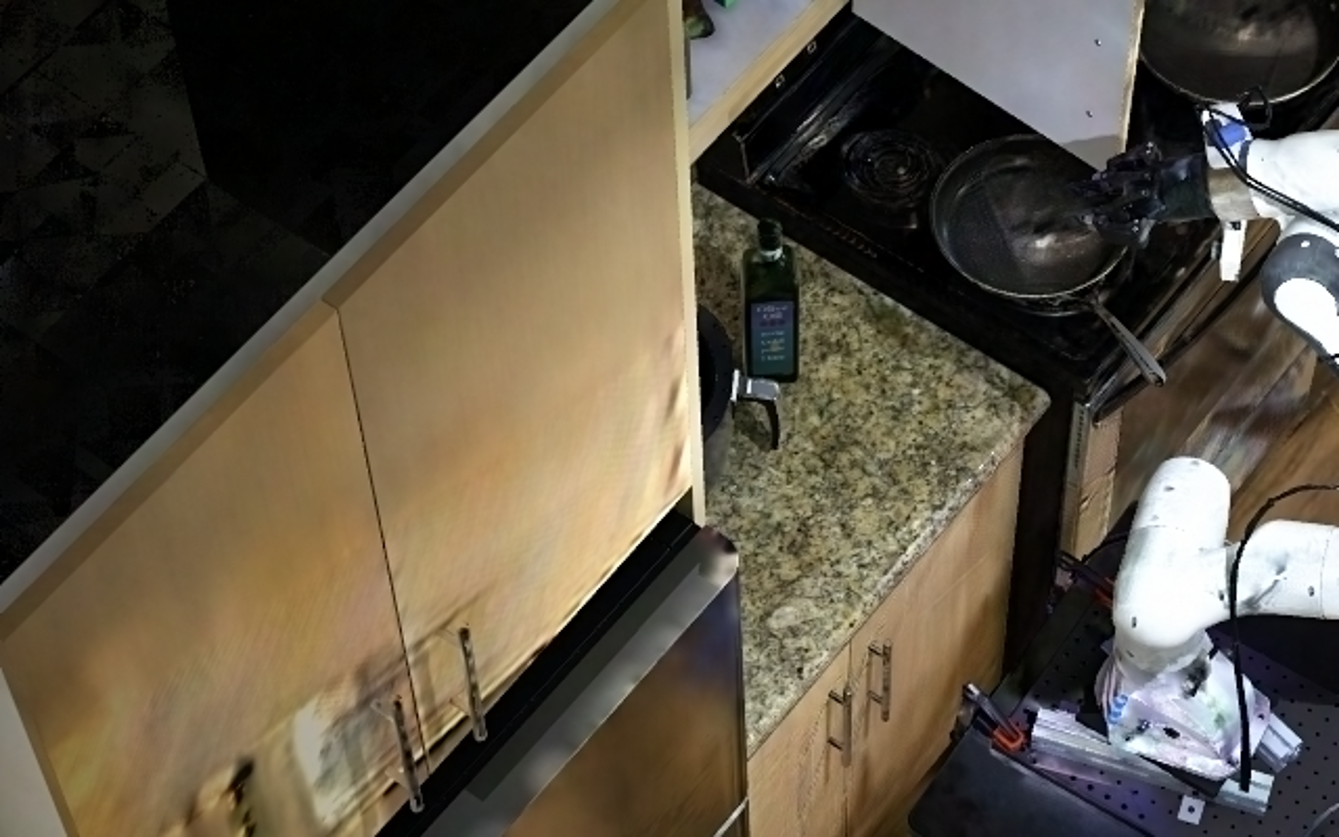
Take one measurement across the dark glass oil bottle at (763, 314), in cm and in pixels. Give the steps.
True size ≈ 7.3 cm
Opposite edges: (743, 314), (798, 314)
Size in pixels = 798 - 743 = 55 px
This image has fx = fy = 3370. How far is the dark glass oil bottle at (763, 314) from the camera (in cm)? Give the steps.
Distance = focal length × true size / size in pixels = 3370 × 7.3 / 55 = 447.3 cm
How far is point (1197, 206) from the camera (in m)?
3.717
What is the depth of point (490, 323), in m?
2.857
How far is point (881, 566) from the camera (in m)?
4.387
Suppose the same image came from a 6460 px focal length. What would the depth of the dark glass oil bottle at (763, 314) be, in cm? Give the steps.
Distance = focal length × true size / size in pixels = 6460 × 7.3 / 55 = 857.4 cm
